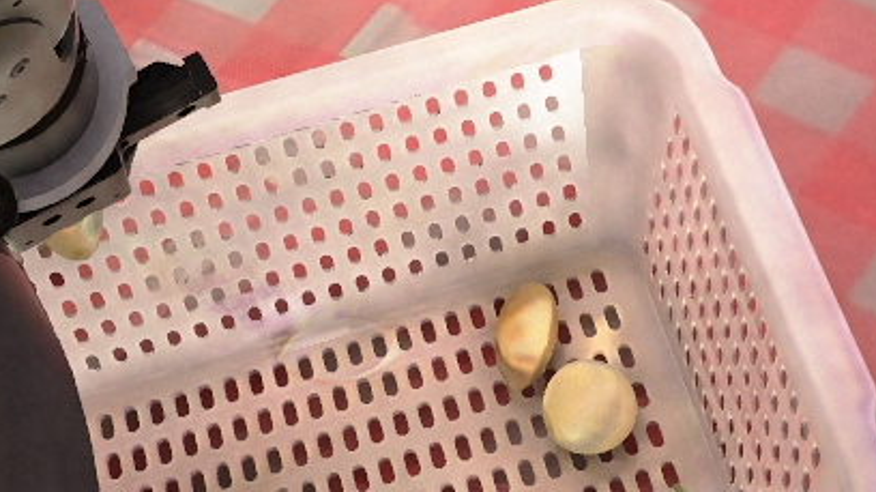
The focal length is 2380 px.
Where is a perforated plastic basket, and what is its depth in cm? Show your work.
Location: (621, 52)
Opposite edges: (107, 240), (809, 240)
Span in pixels = 809 - 107 = 702 px
Real span ≈ 23.3 cm
Distance = focal length · real span / span in pixels = 2380 · 23.3 / 702 = 79.0 cm
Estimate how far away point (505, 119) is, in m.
0.790
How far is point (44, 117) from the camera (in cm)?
58.0
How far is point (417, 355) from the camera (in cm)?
80.7
